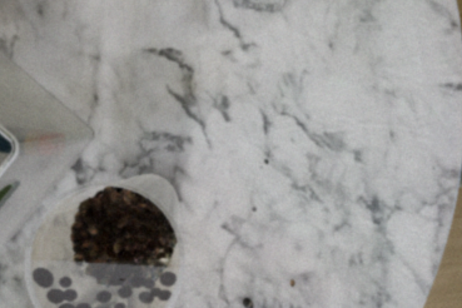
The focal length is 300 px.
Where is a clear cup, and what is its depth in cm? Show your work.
Pixel: (78, 307)
Edges: (25, 274), (185, 256)
Apparent size = √((185 - 25)² + (274 - 256)²) = 161 px
Actual size ≈ 9.7 cm
Depth = focal length · actual size / apparent size = 300 · 9.7 / 161 = 18.1 cm
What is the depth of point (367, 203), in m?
0.298
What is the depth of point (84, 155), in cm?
30.6
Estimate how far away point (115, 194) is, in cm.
21.2
